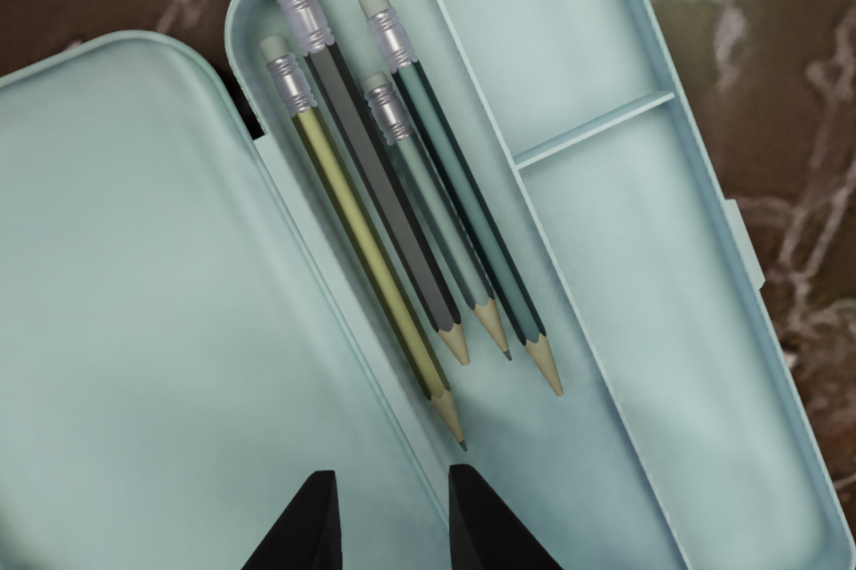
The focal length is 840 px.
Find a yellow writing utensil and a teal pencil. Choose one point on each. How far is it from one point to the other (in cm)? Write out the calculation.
Yellow writing utensil: pixel (372, 255), depth: about 20.9 cm
Teal pencil: pixel (415, 166), depth: about 20.2 cm
Gap in the image plane: about 2.3 cm
Depth gap = 20.9 - 20.2 = 0.7 cm
Total distance = sqrt(gap in the image plane^2 + depth gap^2) = sqrt(2.3^2 + 0.7^2) = 2.4 cm
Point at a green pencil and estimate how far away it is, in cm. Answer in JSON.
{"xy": [452, 166], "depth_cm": 20.2}
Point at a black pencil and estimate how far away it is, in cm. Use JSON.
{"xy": [435, 305], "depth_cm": 21.0}
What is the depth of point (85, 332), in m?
0.185
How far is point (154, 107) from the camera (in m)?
0.187
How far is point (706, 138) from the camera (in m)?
0.206
